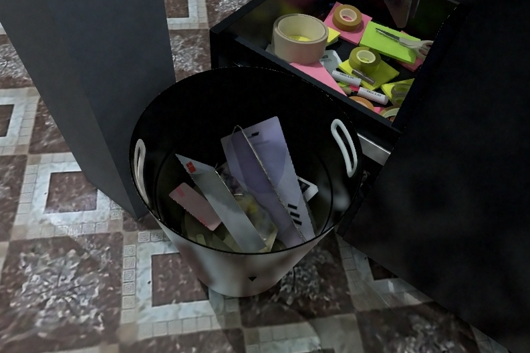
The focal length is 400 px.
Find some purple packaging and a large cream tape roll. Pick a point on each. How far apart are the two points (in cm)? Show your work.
Purple packaging: at (262, 165), depth ≈ 56.9 cm
Large cream tape roll: at (318, 43), depth ≈ 62.5 cm
Difference across the image ≈ 21.5 cm
Depth difference = 62.5 − 56.9 = 5.6 cm
Straight-line distance = √(difference across the image² + depth difference²) = √(21.5² + 5.6²) = 22.2 cm
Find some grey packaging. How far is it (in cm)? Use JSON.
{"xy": [206, 173], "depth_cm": 56.3}
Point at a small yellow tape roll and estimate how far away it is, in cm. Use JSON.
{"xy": [372, 57], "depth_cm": 68.5}
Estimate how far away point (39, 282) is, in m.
0.660
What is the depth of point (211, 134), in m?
0.618
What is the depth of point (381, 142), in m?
0.531
